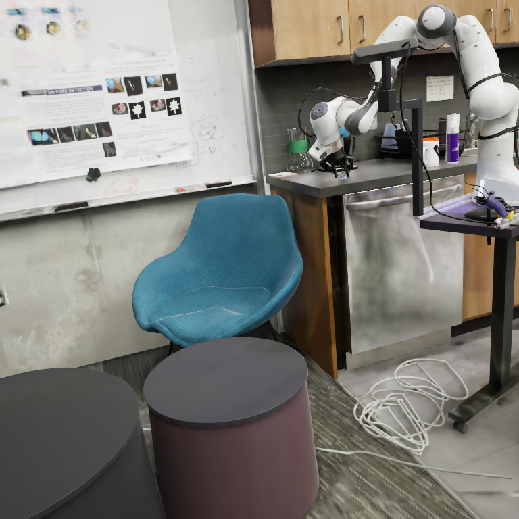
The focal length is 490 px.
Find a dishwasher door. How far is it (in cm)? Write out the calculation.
Pixel: (380, 263)
Edge pixels: (398, 185), (407, 339)
Size in the image = sqrt((407 - 398)^2 + (339 - 185)^2) = 154 px
True size ≈ 70.0 cm
Distance = focal length * true size / size in the image = 490 * 70.0 / 154 = 222.7 cm
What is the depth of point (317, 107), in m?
1.730
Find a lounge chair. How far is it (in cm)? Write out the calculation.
Pixel: (224, 249)
Edge pixels: (134, 283), (302, 261)
Size in the image = sqrt((302 - 134)^2 + (283 - 261)^2) = 169 px
True size ≈ 75.5 cm
Distance = focal length * true size / size in the image = 490 * 75.5 / 169 = 218.9 cm
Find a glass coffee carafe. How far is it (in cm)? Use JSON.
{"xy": [302, 162], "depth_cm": 236.4}
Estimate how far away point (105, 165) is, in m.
2.309
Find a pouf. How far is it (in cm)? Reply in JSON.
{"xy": [239, 430], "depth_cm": 128.1}
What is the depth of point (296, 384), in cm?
139.8
